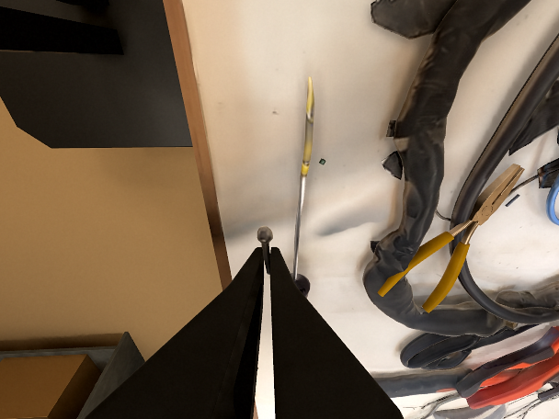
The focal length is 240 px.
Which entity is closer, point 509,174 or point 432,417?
point 509,174

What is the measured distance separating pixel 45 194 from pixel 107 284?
1.841ft

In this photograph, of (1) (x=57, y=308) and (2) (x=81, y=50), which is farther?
(1) (x=57, y=308)

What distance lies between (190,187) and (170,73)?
52.3 centimetres

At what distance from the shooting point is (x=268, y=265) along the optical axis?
4.28 inches

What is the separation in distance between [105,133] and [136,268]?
848 millimetres

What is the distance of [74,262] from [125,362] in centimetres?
74.1

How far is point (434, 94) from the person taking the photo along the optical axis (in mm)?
117

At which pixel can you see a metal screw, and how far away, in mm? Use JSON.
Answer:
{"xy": [264, 233], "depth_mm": 97}

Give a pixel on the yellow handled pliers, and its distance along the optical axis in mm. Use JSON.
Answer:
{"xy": [502, 191], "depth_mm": 158}

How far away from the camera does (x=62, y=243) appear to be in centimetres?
121.5

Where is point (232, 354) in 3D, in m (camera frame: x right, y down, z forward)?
(-0.009, 0.029, 0.050)

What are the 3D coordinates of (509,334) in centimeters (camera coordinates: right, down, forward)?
(24.0, 12.9, 24.7)

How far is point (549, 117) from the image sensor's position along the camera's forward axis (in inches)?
5.37

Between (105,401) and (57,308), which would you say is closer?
(105,401)

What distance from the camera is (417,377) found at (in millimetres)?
297

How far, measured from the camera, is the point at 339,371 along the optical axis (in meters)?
0.044

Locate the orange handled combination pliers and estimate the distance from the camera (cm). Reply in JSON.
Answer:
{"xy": [552, 356], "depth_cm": 25.3}

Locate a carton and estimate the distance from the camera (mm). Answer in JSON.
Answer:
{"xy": [58, 390], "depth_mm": 1355}

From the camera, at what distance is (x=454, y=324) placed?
0.210m

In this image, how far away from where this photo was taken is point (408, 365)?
275mm
